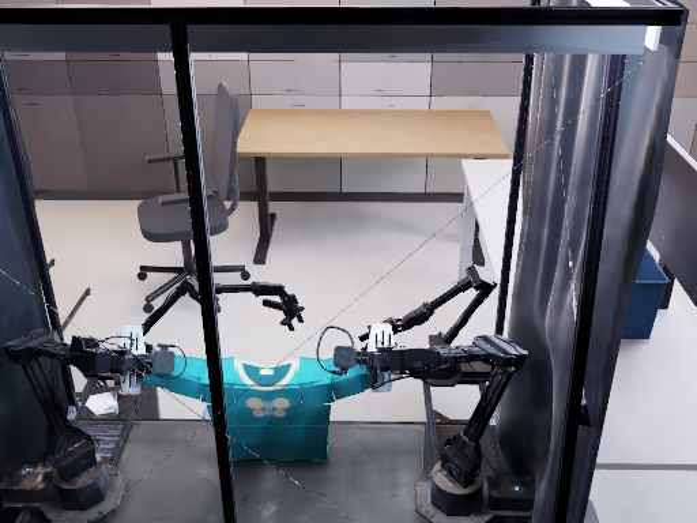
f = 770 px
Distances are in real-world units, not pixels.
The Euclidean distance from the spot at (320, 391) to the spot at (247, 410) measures 0.20 m.
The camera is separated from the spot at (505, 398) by 2.03 m.
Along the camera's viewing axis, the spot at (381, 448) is 2.11 m out.
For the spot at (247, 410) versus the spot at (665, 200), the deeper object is the spot at (665, 200).
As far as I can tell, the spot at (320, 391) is 1.87 m from the camera.
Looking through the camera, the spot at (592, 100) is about 1.30 m away.
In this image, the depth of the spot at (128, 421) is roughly 2.19 m.
